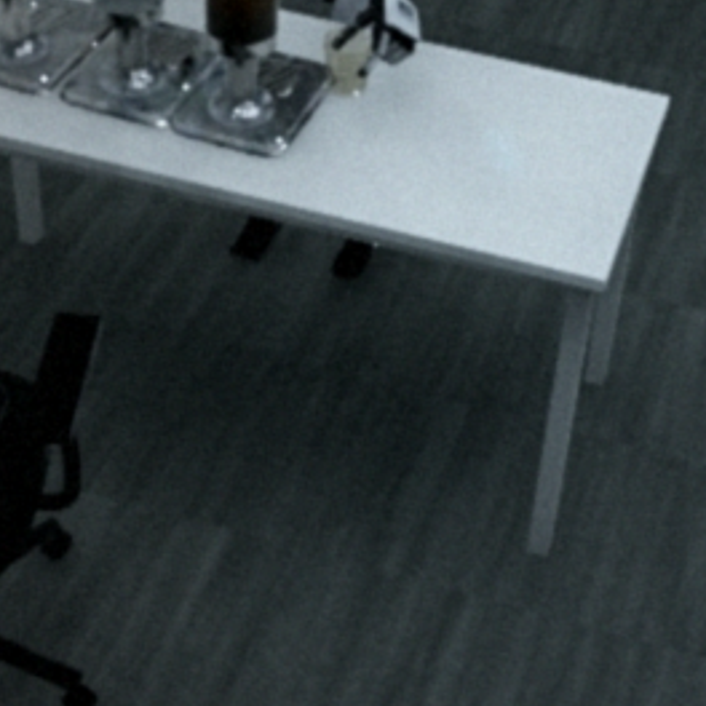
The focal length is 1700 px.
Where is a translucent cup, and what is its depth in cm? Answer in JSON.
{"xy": [343, 76], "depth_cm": 304.4}
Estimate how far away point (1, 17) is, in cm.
305.4
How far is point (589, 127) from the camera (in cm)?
315.0
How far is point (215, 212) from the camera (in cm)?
400.6
